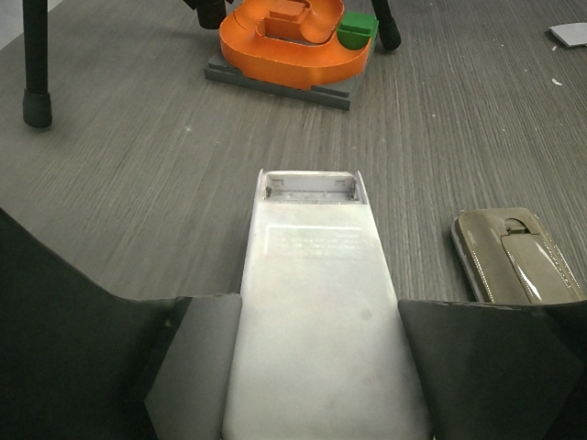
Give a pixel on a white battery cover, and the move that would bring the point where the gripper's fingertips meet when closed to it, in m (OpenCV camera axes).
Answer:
(568,36), offset (0.266, -0.206, 0.234)

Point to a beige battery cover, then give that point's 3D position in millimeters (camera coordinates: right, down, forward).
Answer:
(533,270), at (117, 25, 169)

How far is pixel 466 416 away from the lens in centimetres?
7.3

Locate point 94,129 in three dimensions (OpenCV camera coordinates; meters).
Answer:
(-0.149, -0.068, 0.260)

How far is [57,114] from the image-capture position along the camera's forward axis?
0.886ft

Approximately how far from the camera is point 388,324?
0.356 ft

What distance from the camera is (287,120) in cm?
27.1

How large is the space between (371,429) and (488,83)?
31.8 cm

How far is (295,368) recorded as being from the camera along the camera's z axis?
97 millimetres

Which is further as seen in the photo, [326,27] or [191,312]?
[326,27]

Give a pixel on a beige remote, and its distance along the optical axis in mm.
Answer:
[475,257], 185 mm

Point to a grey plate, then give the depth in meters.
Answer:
(345, 91), 0.269 meters

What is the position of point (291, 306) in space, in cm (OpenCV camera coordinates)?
(-0.1, 2.8, 11.3)

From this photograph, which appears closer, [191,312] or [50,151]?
[191,312]

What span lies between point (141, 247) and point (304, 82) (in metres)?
0.172

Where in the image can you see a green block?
(360, 31)

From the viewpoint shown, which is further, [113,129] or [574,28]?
[574,28]

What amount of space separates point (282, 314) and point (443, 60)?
1.037 feet

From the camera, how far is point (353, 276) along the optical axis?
12.4 centimetres

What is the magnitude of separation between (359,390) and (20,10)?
50.8cm

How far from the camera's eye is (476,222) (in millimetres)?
193

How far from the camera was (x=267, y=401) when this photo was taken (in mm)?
90

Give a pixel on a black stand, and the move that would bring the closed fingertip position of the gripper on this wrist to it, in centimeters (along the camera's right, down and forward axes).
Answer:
(38, 33), offset (-17.2, -14.2, 10.9)
